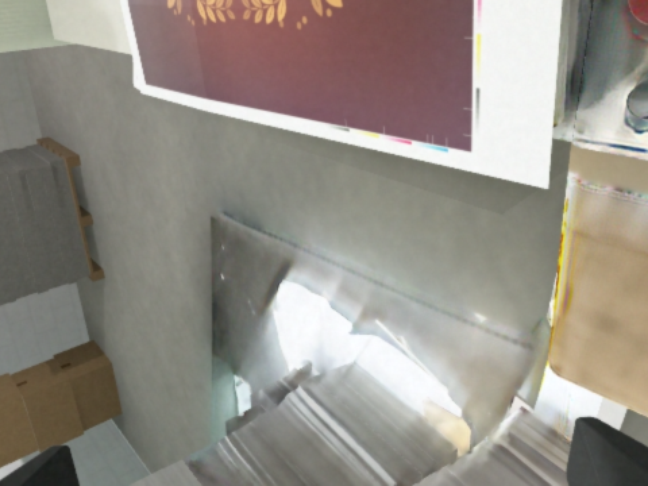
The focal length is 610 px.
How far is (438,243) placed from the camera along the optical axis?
1834mm

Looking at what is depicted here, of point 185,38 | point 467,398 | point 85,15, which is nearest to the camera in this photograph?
point 185,38

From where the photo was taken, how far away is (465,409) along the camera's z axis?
1.958m

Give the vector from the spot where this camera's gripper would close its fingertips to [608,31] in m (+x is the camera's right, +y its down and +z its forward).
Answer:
(0.188, -0.178, 0.296)

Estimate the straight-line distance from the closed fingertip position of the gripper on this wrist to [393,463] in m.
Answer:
1.974

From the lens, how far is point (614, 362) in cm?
57.6

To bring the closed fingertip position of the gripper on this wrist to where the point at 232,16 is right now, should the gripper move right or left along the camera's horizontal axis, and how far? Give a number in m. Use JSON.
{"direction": "left", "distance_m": 0.075}

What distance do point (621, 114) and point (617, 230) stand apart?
0.503 ft

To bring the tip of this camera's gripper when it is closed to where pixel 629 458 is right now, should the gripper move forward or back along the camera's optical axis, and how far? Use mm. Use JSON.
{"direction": "back", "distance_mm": 21}

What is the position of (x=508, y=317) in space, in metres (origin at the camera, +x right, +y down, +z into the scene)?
(0.513, 0.209, 1.706)

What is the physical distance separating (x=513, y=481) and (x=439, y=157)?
55.89 inches

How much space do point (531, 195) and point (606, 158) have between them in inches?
41.12

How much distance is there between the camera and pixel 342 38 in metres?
0.413

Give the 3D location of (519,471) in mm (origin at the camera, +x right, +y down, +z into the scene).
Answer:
(508, 597, 1597)

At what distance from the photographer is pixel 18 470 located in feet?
0.311

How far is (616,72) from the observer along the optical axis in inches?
16.11

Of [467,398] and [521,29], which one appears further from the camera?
[467,398]

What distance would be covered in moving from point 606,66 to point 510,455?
1432 mm

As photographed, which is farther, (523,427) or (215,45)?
(523,427)

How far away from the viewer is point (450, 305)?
1871 mm

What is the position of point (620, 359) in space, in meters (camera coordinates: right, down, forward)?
(0.274, 0.108, 0.571)

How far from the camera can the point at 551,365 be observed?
2.082ft

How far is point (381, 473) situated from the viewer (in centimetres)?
193.6

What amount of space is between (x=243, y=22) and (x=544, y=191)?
1.175 meters

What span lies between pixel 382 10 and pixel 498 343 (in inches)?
59.96

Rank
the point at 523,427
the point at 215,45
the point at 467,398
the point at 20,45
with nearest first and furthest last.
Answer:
1. the point at 215,45
2. the point at 20,45
3. the point at 523,427
4. the point at 467,398
